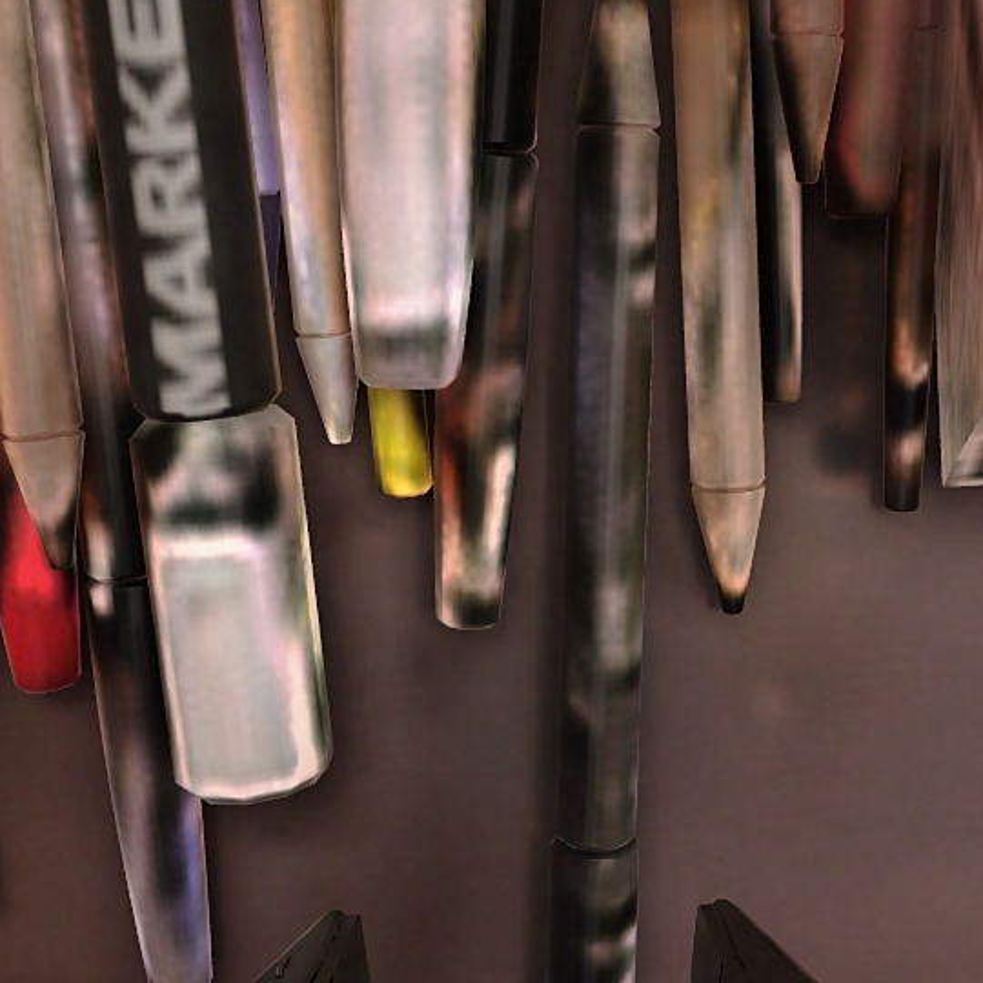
Along the gripper's pointing direction, the pen at pixel (603, 304) lies ahead of the fingertips by 63 mm.
To line the gripper up with the pencil at pixel (727, 233), it needs to move 22 mm right.
To bring the tool in line with the black marker at pixel (199, 195), nudge it left.
